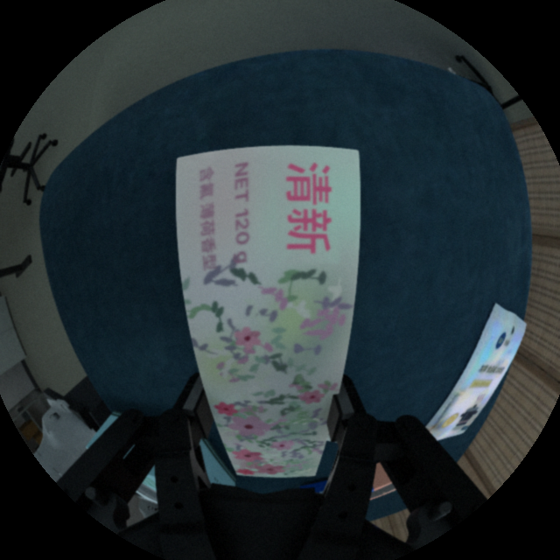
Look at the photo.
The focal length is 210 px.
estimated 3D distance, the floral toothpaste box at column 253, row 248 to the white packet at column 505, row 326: 0.338 m
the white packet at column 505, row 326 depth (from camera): 0.159 m
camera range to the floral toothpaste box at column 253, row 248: 0.065 m
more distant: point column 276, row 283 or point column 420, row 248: point column 420, row 248
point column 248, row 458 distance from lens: 0.098 m
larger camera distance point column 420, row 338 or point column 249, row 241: point column 420, row 338
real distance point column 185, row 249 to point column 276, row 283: 0.033 m
